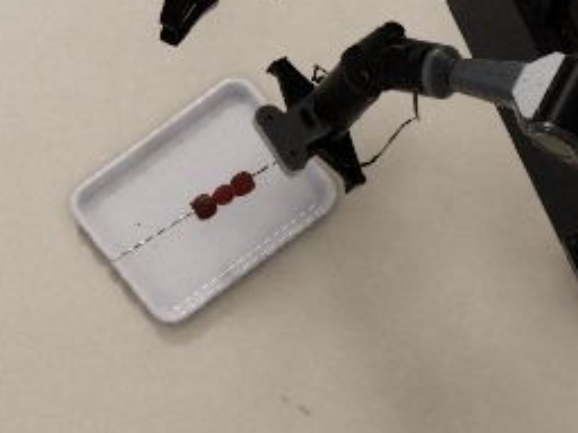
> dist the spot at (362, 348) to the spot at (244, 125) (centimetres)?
Around 29 centimetres.
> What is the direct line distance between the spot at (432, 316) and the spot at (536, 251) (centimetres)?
Around 14 centimetres.
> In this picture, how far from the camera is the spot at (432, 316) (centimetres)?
Around 380 centimetres.
